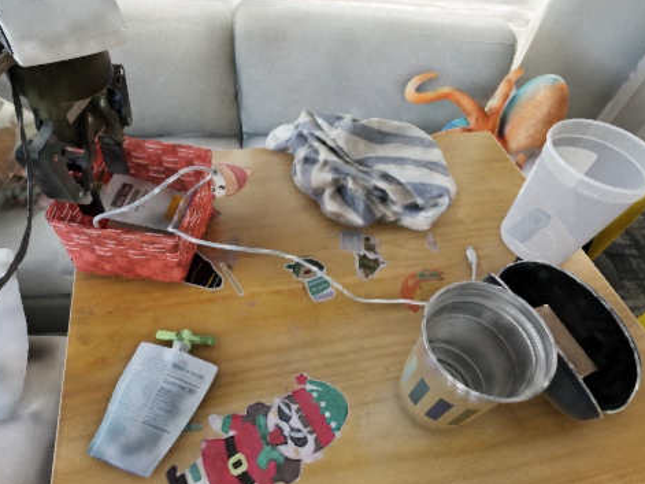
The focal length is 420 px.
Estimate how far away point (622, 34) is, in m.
1.487
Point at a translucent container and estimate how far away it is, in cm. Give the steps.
Pixel: (618, 176)
Endpoints: (542, 148), (603, 227)
Apparent size = √((603 − 542)² + (227 − 148)²) = 100 px
Real size ≈ 10.6 cm
Depth = focal length × real size / apparent size = 420 × 10.6 / 100 = 44.5 cm
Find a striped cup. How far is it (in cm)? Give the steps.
Pixel: (516, 357)
Endpoints: (402, 374), (544, 320)
Apparent size = √((544 − 402)² + (374 − 320)²) = 152 px
Real size ≈ 11.8 cm
Depth = focal length × real size / apparent size = 420 × 11.8 / 152 = 32.6 cm
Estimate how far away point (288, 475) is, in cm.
35.2
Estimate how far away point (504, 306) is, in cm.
33.8
